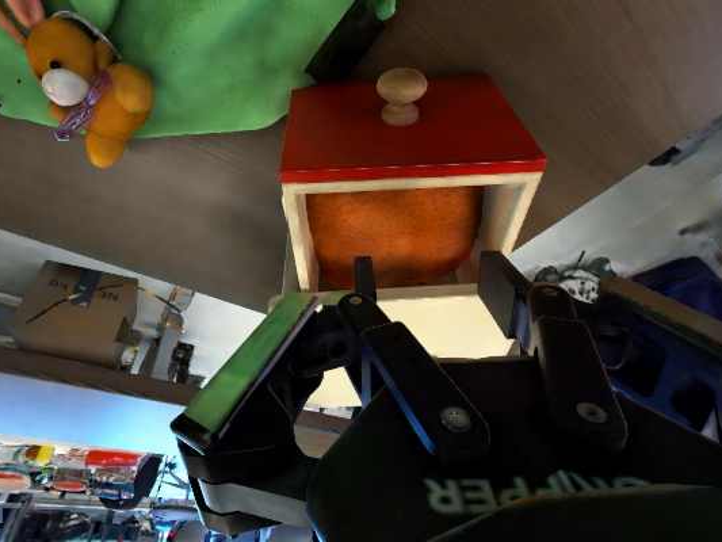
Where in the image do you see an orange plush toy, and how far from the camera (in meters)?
(99, 106), 0.186 meters

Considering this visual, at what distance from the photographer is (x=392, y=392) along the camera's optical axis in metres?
0.088

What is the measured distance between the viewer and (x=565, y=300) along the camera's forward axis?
0.121 meters

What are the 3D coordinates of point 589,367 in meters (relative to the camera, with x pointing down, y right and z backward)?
(0.021, 0.050, -0.086)

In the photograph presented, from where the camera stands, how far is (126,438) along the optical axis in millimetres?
317

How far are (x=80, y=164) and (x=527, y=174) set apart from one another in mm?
279

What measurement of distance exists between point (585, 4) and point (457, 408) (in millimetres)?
228

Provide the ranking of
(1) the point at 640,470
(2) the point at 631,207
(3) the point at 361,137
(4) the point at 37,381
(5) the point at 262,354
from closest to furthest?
1. (1) the point at 640,470
2. (5) the point at 262,354
3. (3) the point at 361,137
4. (4) the point at 37,381
5. (2) the point at 631,207

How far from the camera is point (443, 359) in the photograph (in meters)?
0.102

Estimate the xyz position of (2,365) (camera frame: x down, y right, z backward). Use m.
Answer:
(0.055, -0.210, -0.211)

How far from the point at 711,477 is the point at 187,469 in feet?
0.317

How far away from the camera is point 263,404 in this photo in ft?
0.274

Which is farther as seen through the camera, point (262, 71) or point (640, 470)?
point (262, 71)

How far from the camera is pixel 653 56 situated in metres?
0.225

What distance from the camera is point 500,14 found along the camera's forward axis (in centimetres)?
20.2

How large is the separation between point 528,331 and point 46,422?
344mm

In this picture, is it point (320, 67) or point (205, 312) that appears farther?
point (205, 312)

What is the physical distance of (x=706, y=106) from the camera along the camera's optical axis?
252mm
